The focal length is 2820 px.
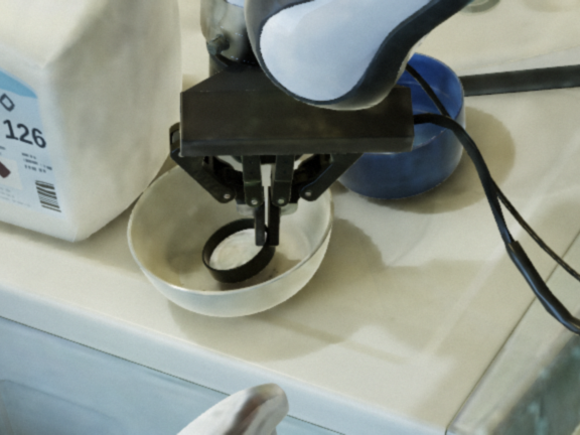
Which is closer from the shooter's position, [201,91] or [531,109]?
[201,91]

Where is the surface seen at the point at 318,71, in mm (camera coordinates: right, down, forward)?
(16, -82, 1597)

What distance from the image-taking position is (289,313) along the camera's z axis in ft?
6.231

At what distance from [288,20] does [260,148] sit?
0.150 meters

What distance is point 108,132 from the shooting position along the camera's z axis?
1.922 m

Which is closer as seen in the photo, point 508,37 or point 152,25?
point 152,25

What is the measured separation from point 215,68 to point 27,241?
0.269 meters

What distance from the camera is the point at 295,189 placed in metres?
1.865

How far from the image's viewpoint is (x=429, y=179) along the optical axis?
6.406ft

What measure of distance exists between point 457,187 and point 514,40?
6.07 inches

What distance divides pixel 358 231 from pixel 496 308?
0.128 m

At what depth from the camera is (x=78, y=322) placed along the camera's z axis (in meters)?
1.937

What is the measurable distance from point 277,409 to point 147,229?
1.167 feet

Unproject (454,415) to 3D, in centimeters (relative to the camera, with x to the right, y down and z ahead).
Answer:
(10.5, 12.7, 180.9)

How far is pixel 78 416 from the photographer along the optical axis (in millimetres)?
2029

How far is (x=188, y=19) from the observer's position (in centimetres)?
213.9

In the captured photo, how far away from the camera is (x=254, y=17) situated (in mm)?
1609

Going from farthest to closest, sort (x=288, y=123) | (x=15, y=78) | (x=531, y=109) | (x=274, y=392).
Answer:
(x=531, y=109) > (x=15, y=78) > (x=288, y=123) > (x=274, y=392)

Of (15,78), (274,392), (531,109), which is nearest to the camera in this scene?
(274,392)

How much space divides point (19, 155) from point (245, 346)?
207 millimetres

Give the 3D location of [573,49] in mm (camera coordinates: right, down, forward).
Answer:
(204, -121, 2031)

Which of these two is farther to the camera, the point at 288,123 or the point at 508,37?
the point at 508,37

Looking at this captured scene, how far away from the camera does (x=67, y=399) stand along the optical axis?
2014 millimetres
